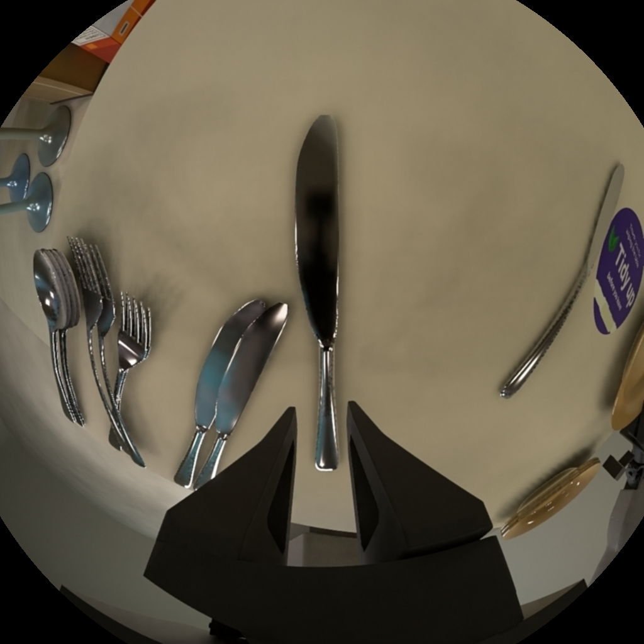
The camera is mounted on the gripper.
> Which sits in front relative to the camera, the surface at (362, 535) or the silver knife at (317, 179)?
surface at (362, 535)
> What distance separates the surface at (186, 324) from the camera? I need it in millimeters. Leave out the unit.
131
> Please compute the straight-line distance between the silver knife at (317, 179) and the surface at (317, 535). I need it in millimeters. Leave out the unit.
481
